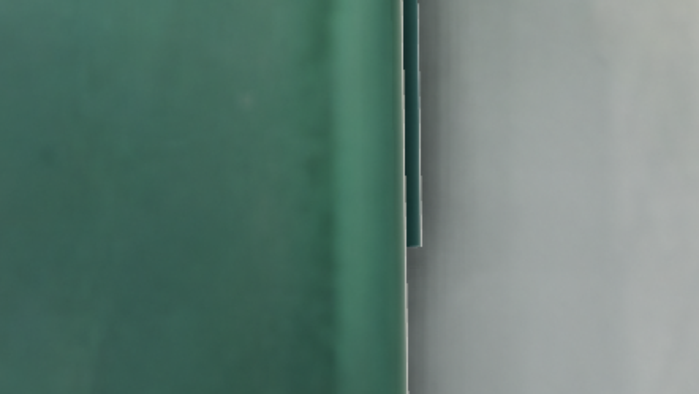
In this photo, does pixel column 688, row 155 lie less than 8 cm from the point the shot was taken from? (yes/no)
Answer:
no
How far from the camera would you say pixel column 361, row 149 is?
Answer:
around 9.8 cm
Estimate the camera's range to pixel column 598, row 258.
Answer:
around 12.5 cm
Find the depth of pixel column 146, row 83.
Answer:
around 9.7 cm
